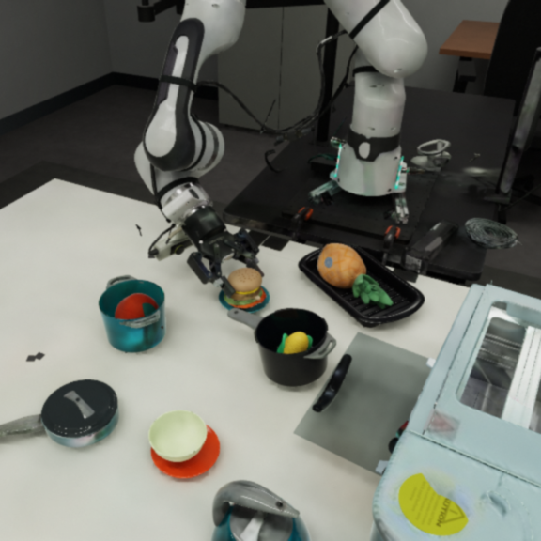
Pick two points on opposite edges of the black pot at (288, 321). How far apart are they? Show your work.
Actual span ≈ 11.9 cm
Edges: (259, 354), (319, 315)
Span in the image = √((319 − 259)² + (354 − 315)²) = 72 px
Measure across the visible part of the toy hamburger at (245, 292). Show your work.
Actual span ≈ 7.5 cm
Edges: (245, 267), (245, 307)
Span in the image = 307 − 267 = 40 px
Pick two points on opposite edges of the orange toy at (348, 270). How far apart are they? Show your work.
Actual span ≈ 15.0 cm
Edges: (319, 253), (385, 292)
Span in the image = √((385 − 319)² + (292 − 253)²) = 77 px
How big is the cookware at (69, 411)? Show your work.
Actual span ≈ 11.2 cm
Edges: (42, 421), (116, 396)
Span in the image = √((116 − 42)² + (421 − 396)²) = 78 px
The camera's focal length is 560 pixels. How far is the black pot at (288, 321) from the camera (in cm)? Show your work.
Depth = focal length × actual span ÷ span in the image = 560 × 11.9 ÷ 72 = 92.6 cm
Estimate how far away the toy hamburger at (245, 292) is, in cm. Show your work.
Depth = focal length × actual span ÷ span in the image = 560 × 7.5 ÷ 40 = 105.0 cm
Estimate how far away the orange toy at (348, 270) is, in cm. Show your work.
Depth = focal length × actual span ÷ span in the image = 560 × 15.0 ÷ 77 = 109.1 cm
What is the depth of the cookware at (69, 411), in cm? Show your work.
Depth = focal length × actual span ÷ span in the image = 560 × 11.2 ÷ 78 = 80.4 cm
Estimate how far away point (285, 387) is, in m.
0.907
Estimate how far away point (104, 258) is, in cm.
122.3
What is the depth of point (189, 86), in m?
0.952
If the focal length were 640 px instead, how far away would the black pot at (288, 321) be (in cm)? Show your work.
Depth = focal length × actual span ÷ span in the image = 640 × 11.9 ÷ 72 = 105.8 cm
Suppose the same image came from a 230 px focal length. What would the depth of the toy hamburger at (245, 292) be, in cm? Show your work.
Depth = focal length × actual span ÷ span in the image = 230 × 7.5 ÷ 40 = 43.1 cm
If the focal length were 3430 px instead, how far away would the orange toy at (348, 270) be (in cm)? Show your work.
Depth = focal length × actual span ÷ span in the image = 3430 × 15.0 ÷ 77 = 668.2 cm
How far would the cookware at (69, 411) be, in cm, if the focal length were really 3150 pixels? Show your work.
Depth = focal length × actual span ÷ span in the image = 3150 × 11.2 ÷ 78 = 452.3 cm
